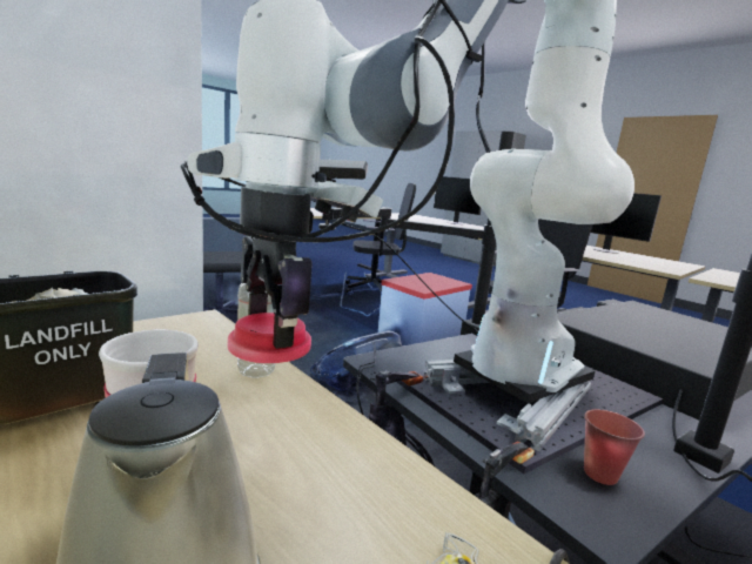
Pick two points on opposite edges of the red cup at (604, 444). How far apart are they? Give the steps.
Actual size ≈ 10.1 cm
Edge pixels: (588, 477), (619, 415)
Apparent size = √((619 - 588)² + (477 - 415)²) = 69 px
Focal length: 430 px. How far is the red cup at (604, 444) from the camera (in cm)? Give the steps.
Depth = focal length × actual size / apparent size = 430 × 10.1 / 69 = 62.9 cm
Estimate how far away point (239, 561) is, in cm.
29.9
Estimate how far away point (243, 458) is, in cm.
52.4
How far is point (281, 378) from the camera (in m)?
0.728
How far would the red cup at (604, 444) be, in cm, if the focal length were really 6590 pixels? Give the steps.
Depth = focal length × actual size / apparent size = 6590 × 10.1 / 69 = 964.6 cm
